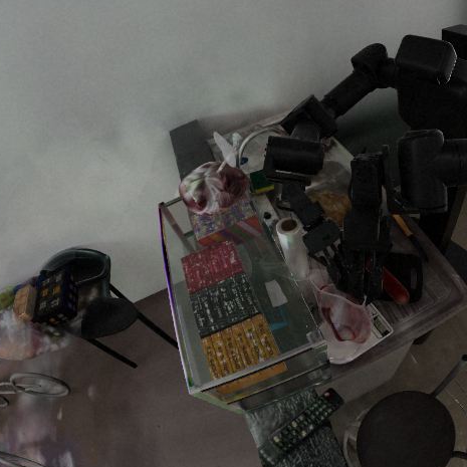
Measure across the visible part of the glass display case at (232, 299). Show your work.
Real size ≈ 21.3 cm
Edge pixels: (171, 314), (297, 285)
Size in the image = √((297 - 171)² + (314 - 285)²) = 129 px
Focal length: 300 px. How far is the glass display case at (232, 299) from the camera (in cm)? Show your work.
Distance from the camera = focal length · real size / size in the image = 300 · 21.3 / 129 = 49.5 cm
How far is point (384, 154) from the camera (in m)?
0.42
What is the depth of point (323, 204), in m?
1.24
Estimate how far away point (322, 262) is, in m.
0.64
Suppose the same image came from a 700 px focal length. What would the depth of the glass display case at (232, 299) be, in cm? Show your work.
Distance from the camera = focal length · real size / size in the image = 700 · 21.3 / 129 = 115.6 cm
